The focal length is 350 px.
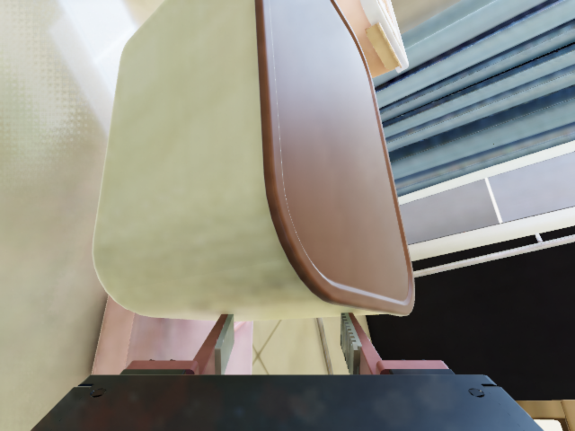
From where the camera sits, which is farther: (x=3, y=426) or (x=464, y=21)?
(x=464, y=21)

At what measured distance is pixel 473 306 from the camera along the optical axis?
0.829 m

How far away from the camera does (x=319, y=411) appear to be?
0.101m

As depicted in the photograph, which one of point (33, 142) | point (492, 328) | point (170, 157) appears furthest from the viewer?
point (492, 328)

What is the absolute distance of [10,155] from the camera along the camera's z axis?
362mm

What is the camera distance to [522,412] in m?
0.101

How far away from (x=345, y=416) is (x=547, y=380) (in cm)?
87.5

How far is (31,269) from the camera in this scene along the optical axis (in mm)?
350

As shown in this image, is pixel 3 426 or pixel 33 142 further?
pixel 33 142

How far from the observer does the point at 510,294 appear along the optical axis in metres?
0.780

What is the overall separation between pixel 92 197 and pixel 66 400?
37.0 centimetres

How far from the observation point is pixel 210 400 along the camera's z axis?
0.348ft

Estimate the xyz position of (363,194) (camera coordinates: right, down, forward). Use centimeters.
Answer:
(4.6, -1.3, 21.1)

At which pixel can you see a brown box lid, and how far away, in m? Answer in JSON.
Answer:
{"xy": [345, 171], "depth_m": 0.195}

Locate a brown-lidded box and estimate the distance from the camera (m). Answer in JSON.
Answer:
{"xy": [191, 143], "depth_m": 0.163}

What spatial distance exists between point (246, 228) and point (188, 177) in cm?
4.5

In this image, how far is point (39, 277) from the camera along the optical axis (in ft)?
1.161

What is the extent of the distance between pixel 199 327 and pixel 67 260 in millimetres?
165

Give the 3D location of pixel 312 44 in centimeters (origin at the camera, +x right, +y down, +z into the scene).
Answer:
(1.5, -10.2, 20.7)
